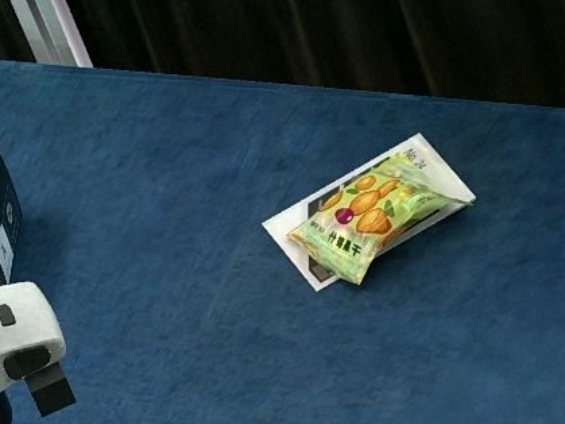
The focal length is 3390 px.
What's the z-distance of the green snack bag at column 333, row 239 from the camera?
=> 8.2 feet, roughly.
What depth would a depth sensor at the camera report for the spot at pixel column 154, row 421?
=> That's 8.0 feet.
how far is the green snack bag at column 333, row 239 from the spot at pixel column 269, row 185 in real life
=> Best guess: 0.3 feet.
